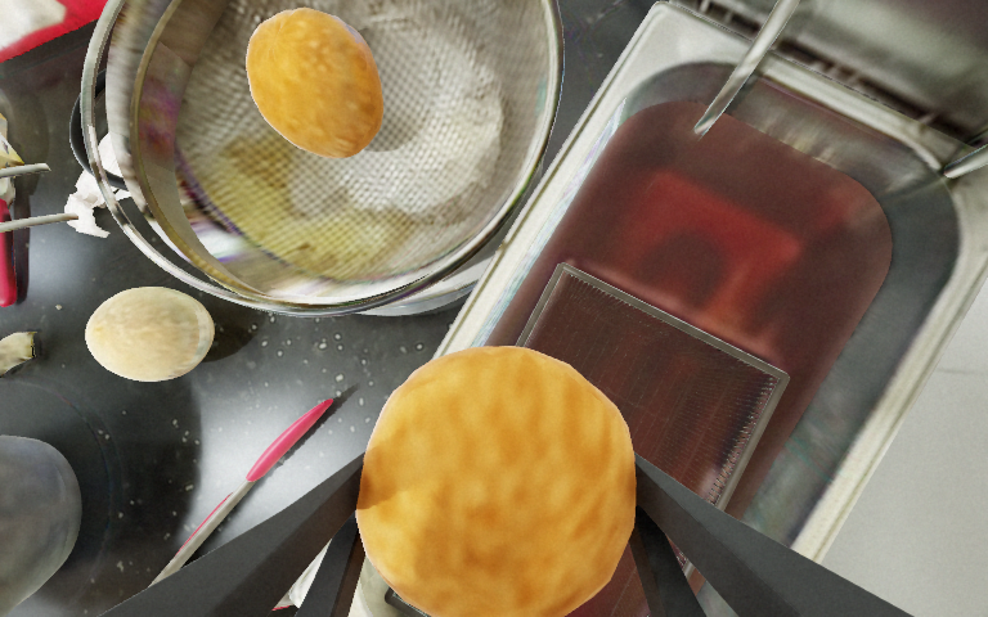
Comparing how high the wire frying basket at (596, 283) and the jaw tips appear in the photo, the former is higher.
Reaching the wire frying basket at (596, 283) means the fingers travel 4.9 centimeters right, 3.6 centimeters up and 7.8 centimeters forward.
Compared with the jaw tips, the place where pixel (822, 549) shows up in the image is lower.
